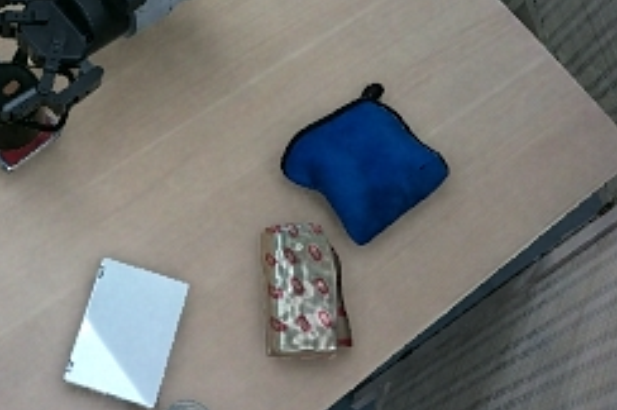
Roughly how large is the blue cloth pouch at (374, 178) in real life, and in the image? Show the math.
Actual span ≈ 14.8 cm
Edges: (323, 118), (404, 213)
Apparent span = √((404 - 323)² + (213 - 118)²) = 125 px
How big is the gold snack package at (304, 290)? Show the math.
Actual span ≈ 15.3 cm
Edges: (301, 222), (309, 359)
Apparent span = √((309 - 301)² + (359 - 222)²) = 137 px
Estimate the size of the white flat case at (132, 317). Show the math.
Actual span ≈ 14.1 cm
Edges: (107, 394), (148, 270)
Apparent span = √((148 - 107)² + (394 - 270)²) = 131 px
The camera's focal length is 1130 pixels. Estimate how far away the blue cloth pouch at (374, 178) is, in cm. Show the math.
Distance from the camera = focal length · actual span / apparent span = 1130 · 14.8 / 125 = 133.8 cm
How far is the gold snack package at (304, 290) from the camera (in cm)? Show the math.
Distance from the camera = focal length · actual span / apparent span = 1130 · 15.3 / 137 = 126.2 cm
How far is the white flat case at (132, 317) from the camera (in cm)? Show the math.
Distance from the camera = focal length · actual span / apparent span = 1130 · 14.1 / 131 = 121.6 cm
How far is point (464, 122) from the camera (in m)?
1.417
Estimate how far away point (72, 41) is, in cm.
110.0
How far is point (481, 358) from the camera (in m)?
1.435
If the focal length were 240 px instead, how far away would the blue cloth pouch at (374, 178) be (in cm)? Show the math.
Distance from the camera = focal length · actual span / apparent span = 240 · 14.8 / 125 = 28.4 cm
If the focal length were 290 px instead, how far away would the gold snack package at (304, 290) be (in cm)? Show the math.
Distance from the camera = focal length · actual span / apparent span = 290 · 15.3 / 137 = 32.4 cm
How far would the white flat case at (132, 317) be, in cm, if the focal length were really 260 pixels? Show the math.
Distance from the camera = focal length · actual span / apparent span = 260 · 14.1 / 131 = 28.0 cm
